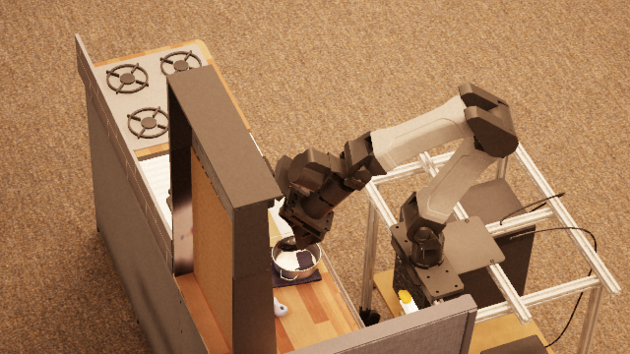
At what distance from the camera does point <494, 267> appear? Use a full sentence. Answer: The z-distance from the camera to point <494, 267> is 3.34 m.
Looking at this photo, what's the depth of point <393, 333>? Use a full sentence. Answer: The depth of point <393, 333> is 2.90 m.
depth of the silver metal pot located at <284, 262>
Use a full sentence. Answer: From where the picture was taken, the silver metal pot located at <284, 262> is about 3.32 m away.
